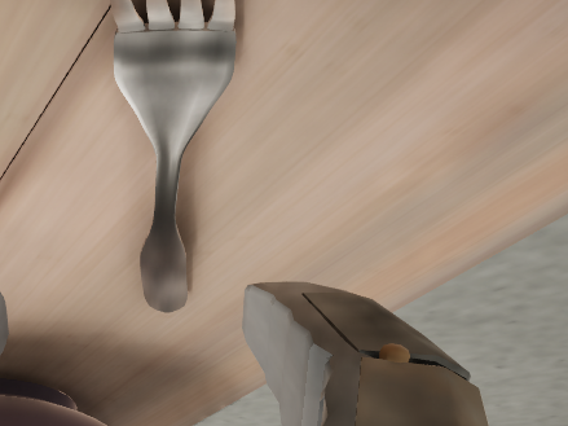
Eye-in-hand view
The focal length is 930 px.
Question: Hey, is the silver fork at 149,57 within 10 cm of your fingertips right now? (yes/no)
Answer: Yes

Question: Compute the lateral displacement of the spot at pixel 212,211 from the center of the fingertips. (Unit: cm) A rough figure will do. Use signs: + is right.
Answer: 2

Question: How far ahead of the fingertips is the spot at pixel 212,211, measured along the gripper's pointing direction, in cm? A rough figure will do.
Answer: 9

